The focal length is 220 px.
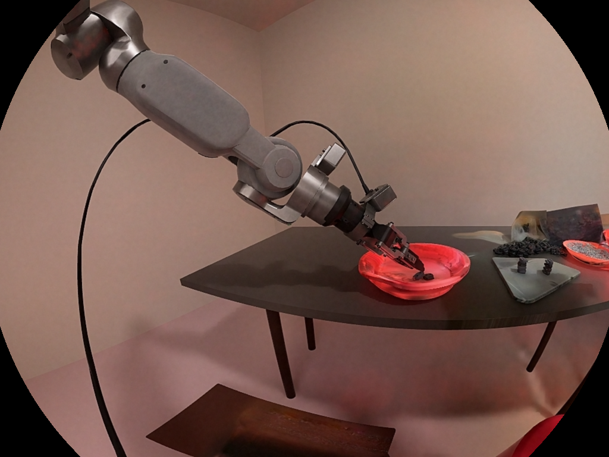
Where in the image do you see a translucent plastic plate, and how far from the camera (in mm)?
(515, 281), 266 mm

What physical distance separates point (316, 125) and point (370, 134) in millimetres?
468

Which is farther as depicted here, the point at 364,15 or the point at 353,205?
the point at 364,15

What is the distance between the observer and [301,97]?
5.387 feet

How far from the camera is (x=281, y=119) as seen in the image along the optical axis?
181.4cm

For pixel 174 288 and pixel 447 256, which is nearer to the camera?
pixel 447 256

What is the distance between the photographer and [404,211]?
1.383m

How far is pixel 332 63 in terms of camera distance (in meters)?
1.396

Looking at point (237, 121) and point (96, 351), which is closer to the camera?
point (237, 121)

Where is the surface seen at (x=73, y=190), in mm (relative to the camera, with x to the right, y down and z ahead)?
(-1322, -220, 747)

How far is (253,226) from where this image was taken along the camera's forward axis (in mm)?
1920

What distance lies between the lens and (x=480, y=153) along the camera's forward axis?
3.230 feet

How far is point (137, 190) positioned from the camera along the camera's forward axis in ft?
3.617

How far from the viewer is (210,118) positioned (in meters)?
0.211

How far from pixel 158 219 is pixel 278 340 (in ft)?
3.746

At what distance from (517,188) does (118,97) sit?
2.558 meters

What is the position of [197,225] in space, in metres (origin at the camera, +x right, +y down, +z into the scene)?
(-0.784, -0.020, 1.481)

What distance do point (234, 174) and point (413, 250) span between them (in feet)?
5.212
